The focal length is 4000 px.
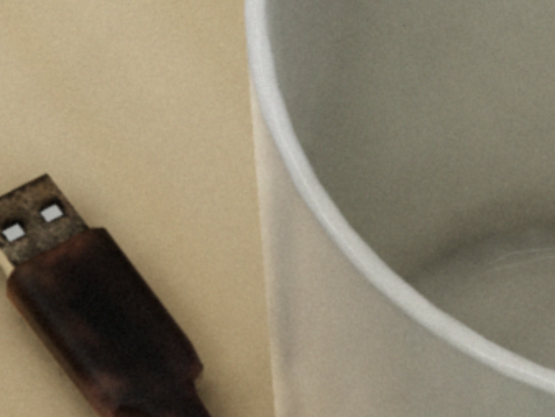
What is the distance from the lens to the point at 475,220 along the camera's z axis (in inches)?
20.93

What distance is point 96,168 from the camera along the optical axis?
0.55 m

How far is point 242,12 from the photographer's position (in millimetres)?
562

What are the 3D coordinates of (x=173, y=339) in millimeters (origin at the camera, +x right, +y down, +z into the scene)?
(-14, 17, 525)

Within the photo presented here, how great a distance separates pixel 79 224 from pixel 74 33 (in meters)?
0.04

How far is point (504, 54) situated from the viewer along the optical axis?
0.50m

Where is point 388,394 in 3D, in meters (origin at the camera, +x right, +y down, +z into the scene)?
(0.012, 0.020, 0.423)

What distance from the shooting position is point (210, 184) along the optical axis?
0.55m

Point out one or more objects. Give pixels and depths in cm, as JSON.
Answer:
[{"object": "black cable", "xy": [76, 324], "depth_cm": 52.6}]

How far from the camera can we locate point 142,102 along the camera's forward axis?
0.55 m

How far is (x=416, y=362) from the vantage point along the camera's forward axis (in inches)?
16.15

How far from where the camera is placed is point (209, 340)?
0.54m
